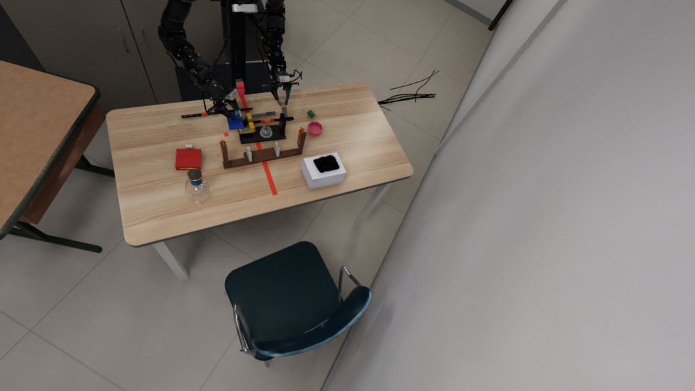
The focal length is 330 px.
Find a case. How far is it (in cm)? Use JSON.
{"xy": [192, 156], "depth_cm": 130.8}
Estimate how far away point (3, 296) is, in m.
1.550
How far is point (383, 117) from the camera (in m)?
1.695
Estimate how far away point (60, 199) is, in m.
1.805
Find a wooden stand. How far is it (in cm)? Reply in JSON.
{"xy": [275, 154], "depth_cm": 142.4}
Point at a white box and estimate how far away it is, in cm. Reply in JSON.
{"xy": [310, 174], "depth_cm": 133.7}
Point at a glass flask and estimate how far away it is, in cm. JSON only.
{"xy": [197, 195], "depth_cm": 118.7}
